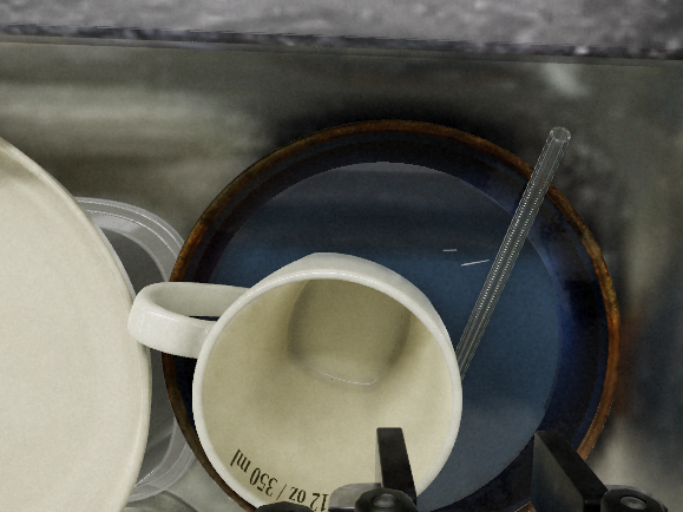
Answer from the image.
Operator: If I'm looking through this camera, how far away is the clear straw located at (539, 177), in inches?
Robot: It's about 10.2 inches away.
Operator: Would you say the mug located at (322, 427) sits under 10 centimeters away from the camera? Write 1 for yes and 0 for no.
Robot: 0
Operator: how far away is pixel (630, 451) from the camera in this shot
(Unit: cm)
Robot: Estimated at 26.5 centimeters.
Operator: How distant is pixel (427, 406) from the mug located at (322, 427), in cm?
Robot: It's about 5.6 centimeters.
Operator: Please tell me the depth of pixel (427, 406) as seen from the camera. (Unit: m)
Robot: Pixel (427, 406) sits about 0.236 meters away.
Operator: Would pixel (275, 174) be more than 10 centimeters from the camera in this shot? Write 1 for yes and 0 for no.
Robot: 1
